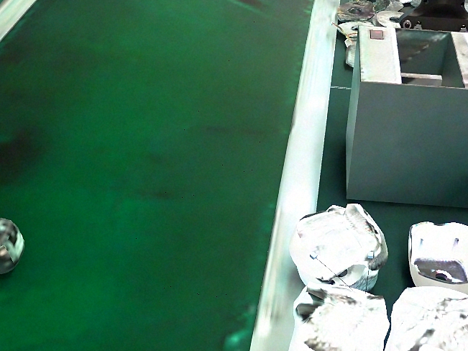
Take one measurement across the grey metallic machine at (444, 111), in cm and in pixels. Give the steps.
True size ≈ 19.0 cm
Edges: (438, 205), (451, 31)
Size in the image = sqrt((451 - 438)^2 + (205 - 31)^2) = 174 px
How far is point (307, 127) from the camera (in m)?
0.969
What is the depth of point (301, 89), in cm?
104.5
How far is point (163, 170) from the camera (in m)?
0.891
